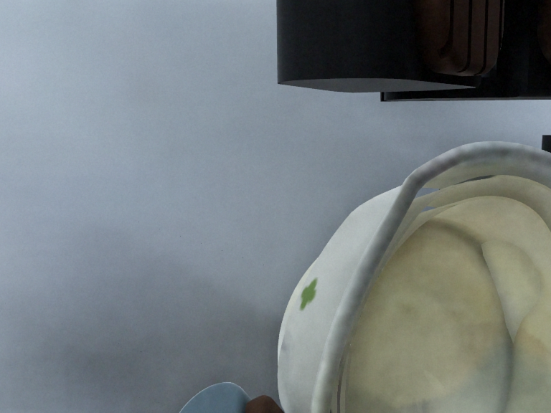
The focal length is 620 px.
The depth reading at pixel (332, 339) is 8.5 cm.
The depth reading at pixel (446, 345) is 12.5 cm.
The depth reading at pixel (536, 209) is 11.1 cm.
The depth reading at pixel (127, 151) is 13.0 cm.
